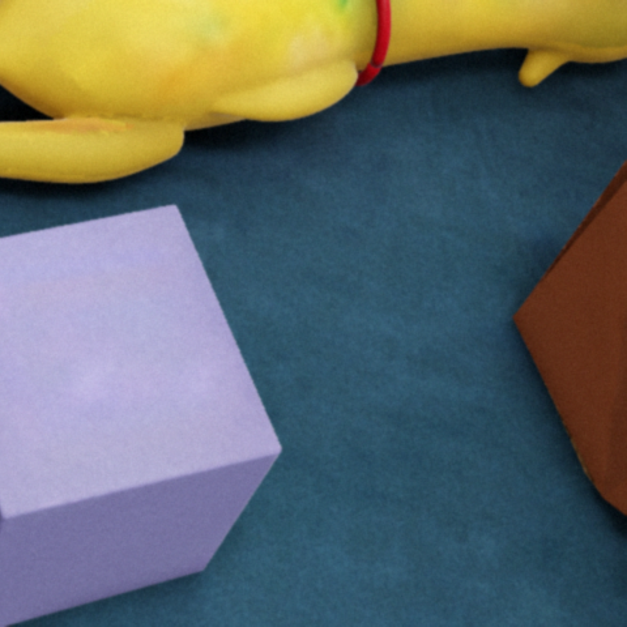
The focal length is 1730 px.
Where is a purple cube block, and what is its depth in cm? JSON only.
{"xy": [146, 418], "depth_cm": 40.5}
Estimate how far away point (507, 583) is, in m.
0.488
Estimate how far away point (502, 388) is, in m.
0.523
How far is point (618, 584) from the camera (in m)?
0.497
